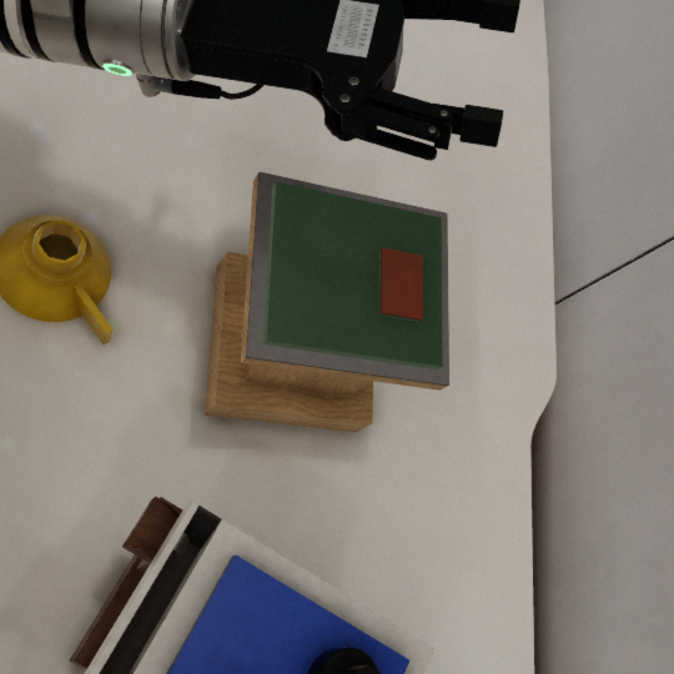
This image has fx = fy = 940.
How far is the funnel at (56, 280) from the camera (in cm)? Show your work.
Real size ≈ 6.9 cm
Endpoints: (42, 320), (77, 222)
Size in pixels = √((77 − 42)² + (320 − 222)²) = 104 px
Depth = focal length × real size ÷ size in pixels = 940 × 6.9 ÷ 104 = 62.4 cm
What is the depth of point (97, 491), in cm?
57.5
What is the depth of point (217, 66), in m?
0.433
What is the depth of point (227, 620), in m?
0.440
